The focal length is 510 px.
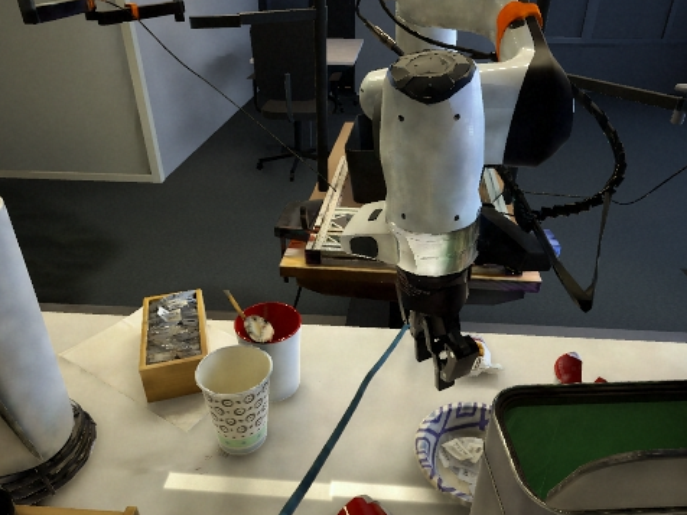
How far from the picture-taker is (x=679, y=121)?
40.70 inches

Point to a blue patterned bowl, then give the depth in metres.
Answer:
[453, 423], 0.648 metres

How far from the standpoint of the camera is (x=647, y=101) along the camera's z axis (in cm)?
107.6

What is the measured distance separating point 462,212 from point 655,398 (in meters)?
0.234

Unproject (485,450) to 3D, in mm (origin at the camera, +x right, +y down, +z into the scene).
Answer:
(121, 164, 429)

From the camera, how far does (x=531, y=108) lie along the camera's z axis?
44.1 cm

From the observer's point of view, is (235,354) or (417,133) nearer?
(417,133)

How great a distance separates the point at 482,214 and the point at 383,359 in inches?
9.22

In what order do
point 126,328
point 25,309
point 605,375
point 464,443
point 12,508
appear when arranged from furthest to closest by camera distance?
1. point 126,328
2. point 605,375
3. point 464,443
4. point 25,309
5. point 12,508

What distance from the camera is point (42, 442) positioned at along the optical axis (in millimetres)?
565

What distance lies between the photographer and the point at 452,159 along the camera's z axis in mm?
394

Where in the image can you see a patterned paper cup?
(224, 387)

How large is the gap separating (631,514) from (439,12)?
0.527m

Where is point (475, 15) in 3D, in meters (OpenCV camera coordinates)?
(0.148, -0.272, 0.568)

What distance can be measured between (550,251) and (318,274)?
80.3cm

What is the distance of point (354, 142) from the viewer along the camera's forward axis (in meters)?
1.594

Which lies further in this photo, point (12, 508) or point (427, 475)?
point (427, 475)

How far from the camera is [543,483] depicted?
490mm

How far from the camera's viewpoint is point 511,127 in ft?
1.479
